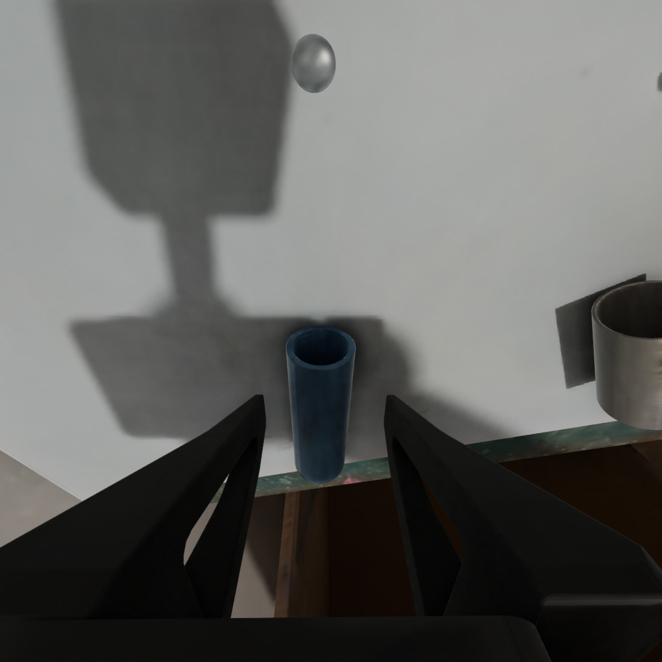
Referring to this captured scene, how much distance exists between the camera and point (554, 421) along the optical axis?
0.147 metres

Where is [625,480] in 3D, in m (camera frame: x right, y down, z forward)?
(0.391, 0.199, 0.410)

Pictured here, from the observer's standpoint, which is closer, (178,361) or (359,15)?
(359,15)

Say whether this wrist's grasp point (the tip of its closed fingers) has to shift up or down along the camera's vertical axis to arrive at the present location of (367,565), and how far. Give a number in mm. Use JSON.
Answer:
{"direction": "down", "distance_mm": 264}

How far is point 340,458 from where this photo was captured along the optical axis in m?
0.128

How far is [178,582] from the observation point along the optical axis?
0.053m

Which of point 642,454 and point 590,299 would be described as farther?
point 642,454

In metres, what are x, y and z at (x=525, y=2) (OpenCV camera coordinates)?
(0.040, -0.067, 0.063)

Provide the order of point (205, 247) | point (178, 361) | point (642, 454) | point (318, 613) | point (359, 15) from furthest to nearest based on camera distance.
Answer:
1. point (642, 454)
2. point (318, 613)
3. point (178, 361)
4. point (205, 247)
5. point (359, 15)

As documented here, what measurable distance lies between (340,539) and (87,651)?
455mm

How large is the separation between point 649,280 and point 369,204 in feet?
0.307

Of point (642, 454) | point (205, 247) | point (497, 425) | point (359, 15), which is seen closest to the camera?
point (359, 15)

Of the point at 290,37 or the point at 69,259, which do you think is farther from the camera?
the point at 69,259

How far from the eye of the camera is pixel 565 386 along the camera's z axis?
0.435 ft

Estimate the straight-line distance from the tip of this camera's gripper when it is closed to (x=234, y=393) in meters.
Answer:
0.042

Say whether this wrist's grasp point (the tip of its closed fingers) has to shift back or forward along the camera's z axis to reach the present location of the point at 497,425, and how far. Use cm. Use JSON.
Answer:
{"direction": "forward", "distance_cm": 3.3}

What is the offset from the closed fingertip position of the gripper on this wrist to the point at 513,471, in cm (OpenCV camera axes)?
(26.5, 17.3, 32.7)

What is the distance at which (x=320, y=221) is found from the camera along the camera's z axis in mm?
89

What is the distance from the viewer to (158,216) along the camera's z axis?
87mm

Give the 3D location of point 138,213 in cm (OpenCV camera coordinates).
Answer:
(-5.4, -3.3, 8.7)

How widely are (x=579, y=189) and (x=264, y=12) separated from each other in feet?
0.292

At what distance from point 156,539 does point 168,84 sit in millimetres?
91

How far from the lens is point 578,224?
9.1cm

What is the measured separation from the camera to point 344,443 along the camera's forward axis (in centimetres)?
12.6

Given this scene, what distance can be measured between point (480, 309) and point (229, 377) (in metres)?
0.099

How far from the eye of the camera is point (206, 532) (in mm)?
86

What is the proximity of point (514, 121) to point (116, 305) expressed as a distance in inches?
5.06
